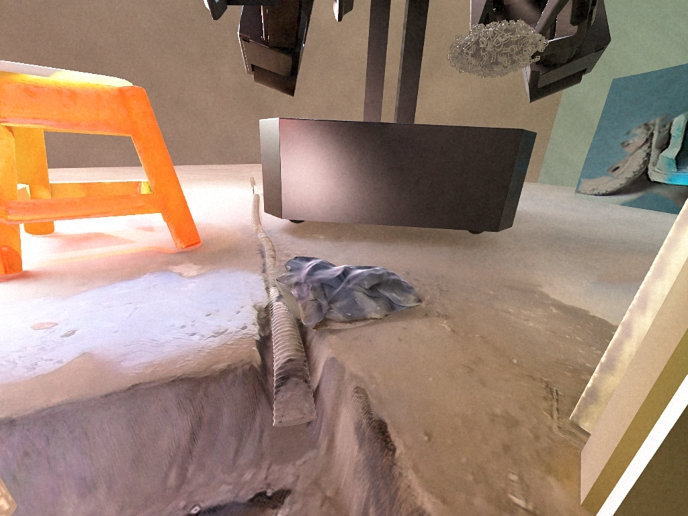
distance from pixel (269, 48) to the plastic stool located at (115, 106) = 27 centimetres
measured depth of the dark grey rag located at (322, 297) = 36 centimetres
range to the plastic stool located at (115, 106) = 45 centimetres
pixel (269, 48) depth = 48 centimetres
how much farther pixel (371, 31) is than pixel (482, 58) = 48 centimetres
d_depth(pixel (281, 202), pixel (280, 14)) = 23 centimetres
